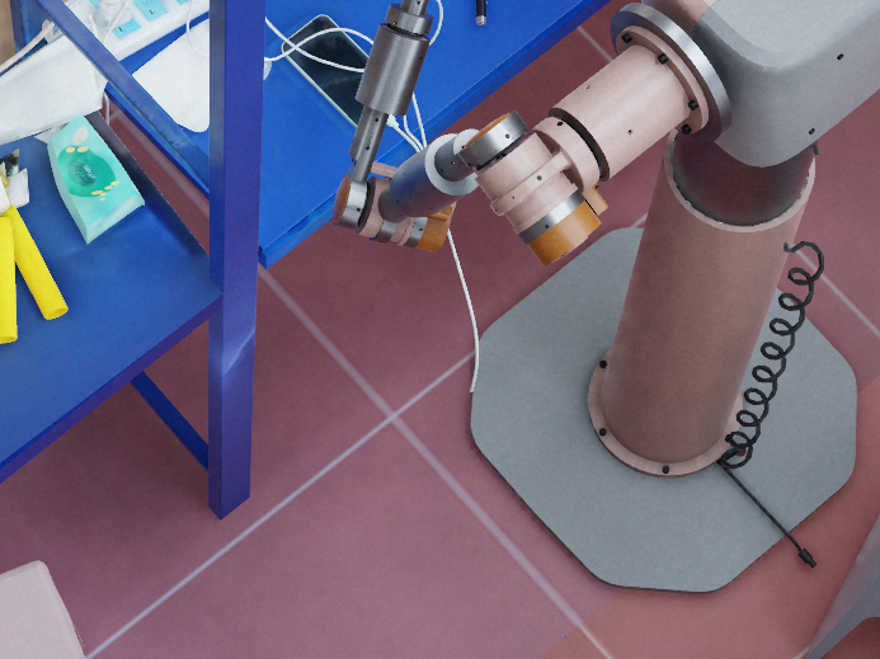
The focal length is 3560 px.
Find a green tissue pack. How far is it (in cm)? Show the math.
Location: (75, 160)
Endpoints: (56, 133), (116, 223)
Span in the image = √((116 − 56)² + (223 − 133)²) = 108 px
Real span ≈ 12.5 cm
Depth = focal length × real span / span in the image = 3560 × 12.5 / 108 = 412.0 cm
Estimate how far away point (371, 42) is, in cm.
423.2
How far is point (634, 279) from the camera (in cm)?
446.8
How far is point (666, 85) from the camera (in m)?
3.632
